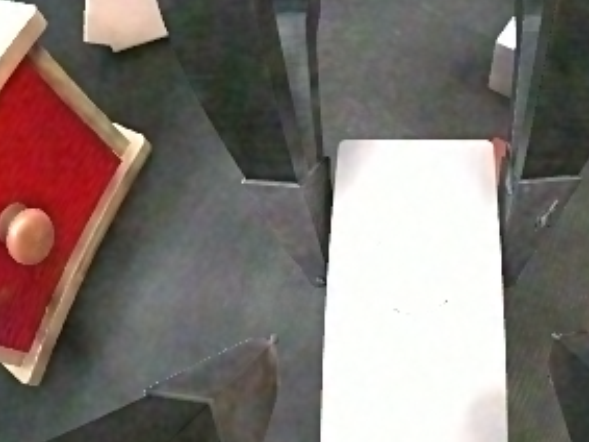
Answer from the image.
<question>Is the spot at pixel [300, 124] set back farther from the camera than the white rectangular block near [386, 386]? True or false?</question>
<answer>true</answer>
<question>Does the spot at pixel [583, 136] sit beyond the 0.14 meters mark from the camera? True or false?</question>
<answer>false</answer>
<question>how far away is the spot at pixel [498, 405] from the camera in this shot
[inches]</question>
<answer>3.1 inches</answer>
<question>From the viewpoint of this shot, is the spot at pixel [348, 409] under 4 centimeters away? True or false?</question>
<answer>false</answer>
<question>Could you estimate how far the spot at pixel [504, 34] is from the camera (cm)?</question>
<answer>19.1 centimeters</answer>
